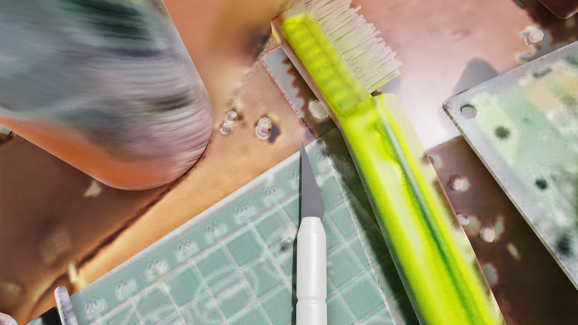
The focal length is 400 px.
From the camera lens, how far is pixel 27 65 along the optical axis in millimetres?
62

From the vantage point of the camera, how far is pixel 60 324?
0.362 ft

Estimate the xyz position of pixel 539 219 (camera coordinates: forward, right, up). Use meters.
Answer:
(0.092, 0.058, -0.013)

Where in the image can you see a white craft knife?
[317, 281]

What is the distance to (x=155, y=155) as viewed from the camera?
106 mm

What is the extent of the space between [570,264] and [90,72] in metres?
0.106

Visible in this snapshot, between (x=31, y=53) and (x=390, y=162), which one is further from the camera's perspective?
(x=390, y=162)

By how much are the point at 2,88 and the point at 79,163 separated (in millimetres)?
38

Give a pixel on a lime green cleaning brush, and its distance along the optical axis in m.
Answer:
[329,51], 0.120 m

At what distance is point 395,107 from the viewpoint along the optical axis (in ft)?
0.353

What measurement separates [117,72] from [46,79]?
12 millimetres

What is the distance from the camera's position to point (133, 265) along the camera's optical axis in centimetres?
11.5

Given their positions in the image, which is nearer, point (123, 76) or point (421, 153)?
point (123, 76)

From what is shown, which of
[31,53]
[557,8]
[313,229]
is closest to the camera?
[31,53]

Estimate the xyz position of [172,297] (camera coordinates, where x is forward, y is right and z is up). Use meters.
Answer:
(0.111, -0.032, -0.038)

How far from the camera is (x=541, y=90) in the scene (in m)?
0.102

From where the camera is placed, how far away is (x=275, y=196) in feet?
0.391

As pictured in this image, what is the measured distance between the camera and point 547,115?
100 mm
